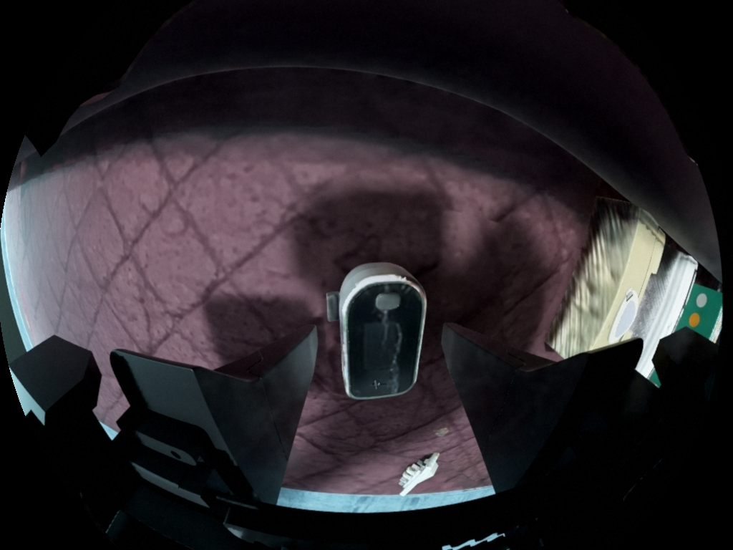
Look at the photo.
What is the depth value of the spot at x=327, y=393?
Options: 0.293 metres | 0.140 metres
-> 0.140 metres
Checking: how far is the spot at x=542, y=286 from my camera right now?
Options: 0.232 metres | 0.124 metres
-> 0.124 metres
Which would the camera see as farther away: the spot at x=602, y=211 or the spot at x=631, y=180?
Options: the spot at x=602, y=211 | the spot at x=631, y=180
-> the spot at x=602, y=211
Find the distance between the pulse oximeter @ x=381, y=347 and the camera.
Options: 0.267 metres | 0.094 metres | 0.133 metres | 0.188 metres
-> 0.094 metres
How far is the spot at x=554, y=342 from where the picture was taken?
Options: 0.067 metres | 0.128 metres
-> 0.128 metres
